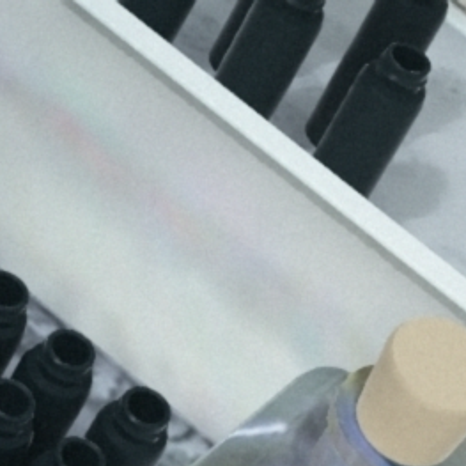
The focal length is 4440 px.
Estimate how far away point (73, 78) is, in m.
1.083
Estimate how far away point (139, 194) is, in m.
1.089
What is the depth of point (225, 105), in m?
1.058
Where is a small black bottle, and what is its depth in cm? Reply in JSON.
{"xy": [387, 117], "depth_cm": 114.0}
